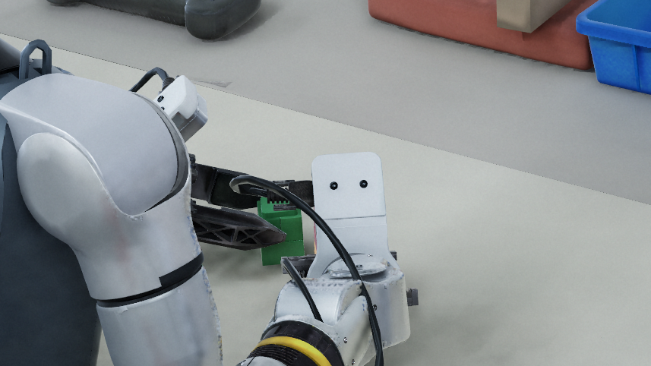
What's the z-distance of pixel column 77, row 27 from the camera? about 2.22 metres
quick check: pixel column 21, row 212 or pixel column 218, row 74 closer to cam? pixel column 21, row 212
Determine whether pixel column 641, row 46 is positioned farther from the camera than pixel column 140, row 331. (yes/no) yes
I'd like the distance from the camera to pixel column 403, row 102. about 2.04 metres
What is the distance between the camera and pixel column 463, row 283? about 1.76 metres
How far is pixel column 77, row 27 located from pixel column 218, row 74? about 0.18 metres
